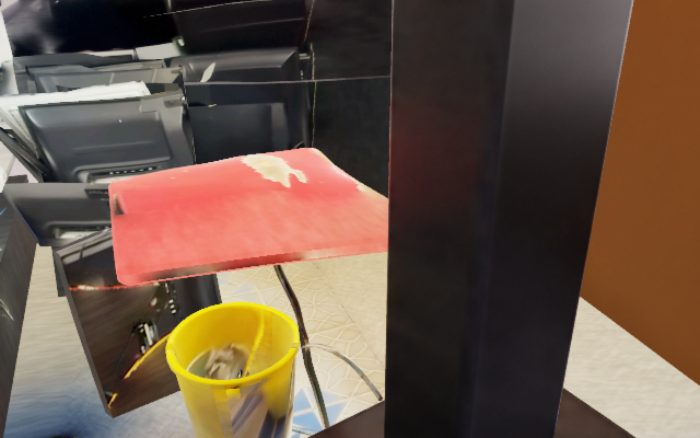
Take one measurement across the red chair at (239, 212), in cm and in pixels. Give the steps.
Physical size ≈ 41.5 cm
Opposite edges: (111, 230), (381, 194)
Apparent size = √((381 - 111)² + (230 - 194)²) = 272 px
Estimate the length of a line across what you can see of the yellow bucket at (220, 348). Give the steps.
Physical size ≈ 27.1 cm
Opposite edges: (171, 370), (295, 370)
Apparent size = 295 - 171 = 124 px
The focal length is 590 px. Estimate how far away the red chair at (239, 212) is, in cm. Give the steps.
Depth = focal length × physical size / apparent size = 590 × 41.5 / 272 = 90.0 cm
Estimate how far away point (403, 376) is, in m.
0.720
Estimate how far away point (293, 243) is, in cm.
80.6
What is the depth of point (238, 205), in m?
0.909
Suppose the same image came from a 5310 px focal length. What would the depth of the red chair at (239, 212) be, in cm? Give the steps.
Depth = focal length × physical size / apparent size = 5310 × 41.5 / 272 = 810.2 cm
